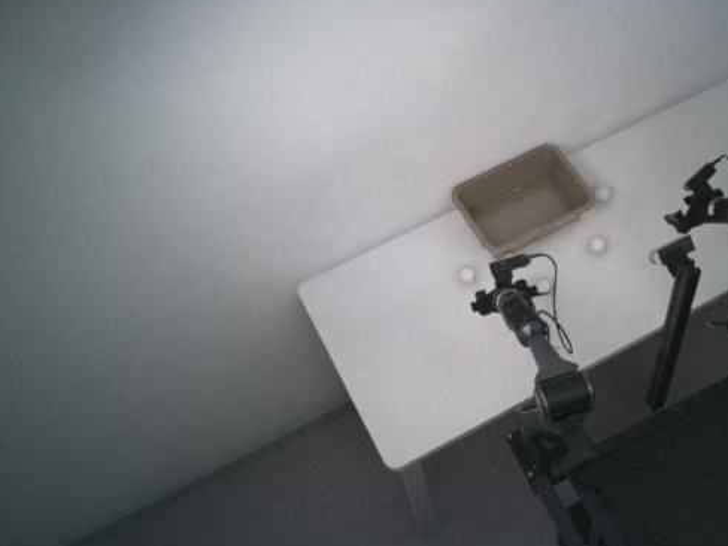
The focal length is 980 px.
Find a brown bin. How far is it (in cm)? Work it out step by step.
Pixel: (493, 197)
Edge pixels: (469, 226), (577, 173)
Apparent size = sqrt((577 - 469)^2 + (226 - 173)^2) = 120 px
Physical size: about 30.5 cm
Distance from the camera = focal length * physical size / apparent size = 980 * 30.5 / 120 = 249.1 cm
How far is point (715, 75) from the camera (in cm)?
269.0
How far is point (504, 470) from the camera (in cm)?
288.5
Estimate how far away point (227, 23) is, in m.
1.715
